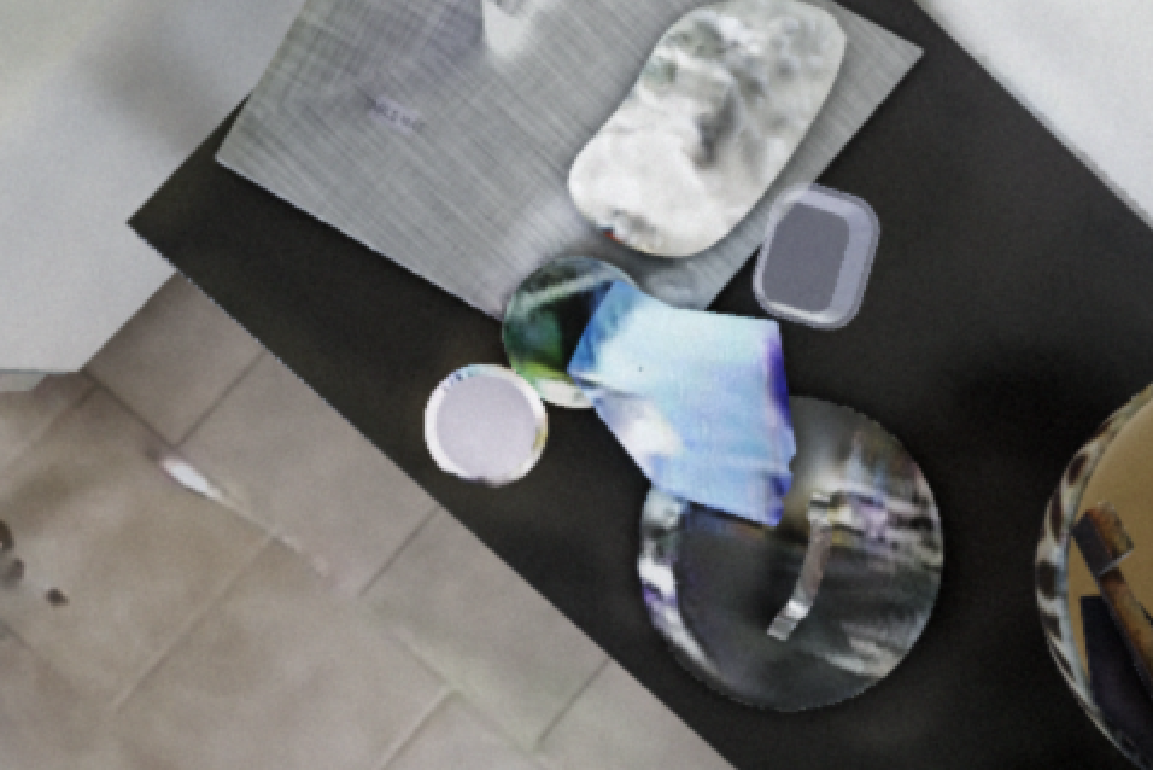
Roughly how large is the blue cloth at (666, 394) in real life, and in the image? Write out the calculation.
Physical size ≈ 16.4 cm
Opposite edges: (567, 367), (793, 429)
Apparent size = √((793 - 567)² + (429 - 367)²) = 234 px
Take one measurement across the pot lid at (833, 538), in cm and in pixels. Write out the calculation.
Physical size ≈ 21.7 cm
Opposite edges: (668, 646), (925, 479)
Apparent size = √((925 - 668)² + (646 - 479)²) = 306 px
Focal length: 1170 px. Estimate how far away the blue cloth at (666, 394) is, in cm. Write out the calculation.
Depth = focal length × physical size / apparent size = 1170 × 16.4 / 234 = 82.0 cm
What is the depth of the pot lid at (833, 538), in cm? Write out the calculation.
Depth = focal length × physical size / apparent size = 1170 × 21.7 / 306 = 83.0 cm
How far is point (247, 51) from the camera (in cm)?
111.9
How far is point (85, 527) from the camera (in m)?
1.502
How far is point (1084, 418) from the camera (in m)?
0.863
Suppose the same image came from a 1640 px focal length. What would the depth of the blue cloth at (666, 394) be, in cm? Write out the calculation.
Depth = focal length × physical size / apparent size = 1640 × 16.4 / 234 = 114.9 cm
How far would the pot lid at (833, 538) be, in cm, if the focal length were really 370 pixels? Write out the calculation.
Depth = focal length × physical size / apparent size = 370 × 21.7 / 306 = 26.2 cm
